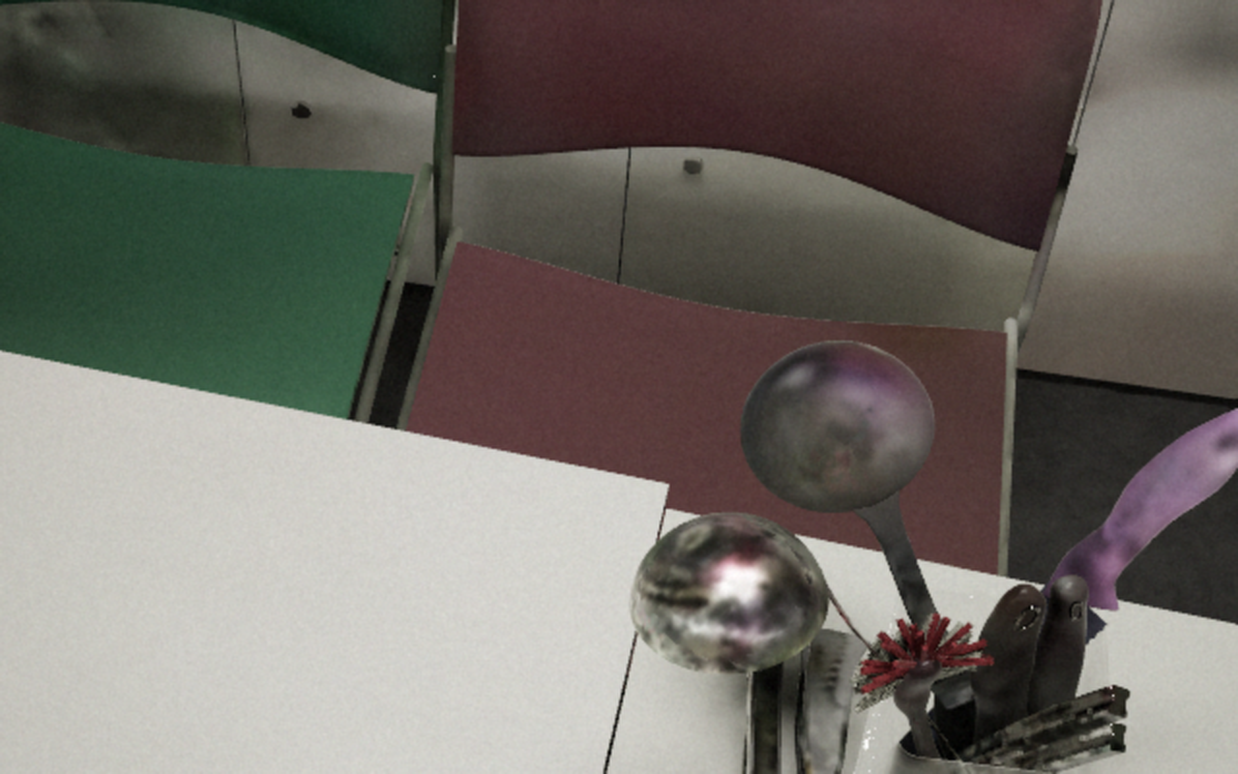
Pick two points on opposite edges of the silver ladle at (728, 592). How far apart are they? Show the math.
Physical span ≈ 8.8 cm
Endpoints: (628, 602), (827, 584)
Apparent span = √((827 - 628)² + (602 - 584)²) = 200 px
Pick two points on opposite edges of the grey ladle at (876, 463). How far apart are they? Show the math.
Physical span ≈ 7.2 cm
Endpoints: (832, 512), (932, 404)
Apparent span = √((932 - 832)² + (512 - 404)²) = 147 px
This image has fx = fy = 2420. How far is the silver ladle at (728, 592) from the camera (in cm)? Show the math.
Depth = focal length · physical span / apparent span = 2420 · 8.8 / 200 = 106.5 cm
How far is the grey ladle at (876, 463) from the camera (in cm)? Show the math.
Depth = focal length · physical span / apparent span = 2420 · 7.2 / 147 = 118.5 cm
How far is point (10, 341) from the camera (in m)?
1.828
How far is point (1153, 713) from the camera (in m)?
1.345
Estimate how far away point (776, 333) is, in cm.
192.0
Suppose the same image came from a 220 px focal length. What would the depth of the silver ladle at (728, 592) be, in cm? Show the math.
Depth = focal length · physical span / apparent span = 220 · 8.8 / 200 = 9.7 cm
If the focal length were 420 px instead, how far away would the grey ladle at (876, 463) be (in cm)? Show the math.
Depth = focal length · physical span / apparent span = 420 · 7.2 / 147 = 20.6 cm
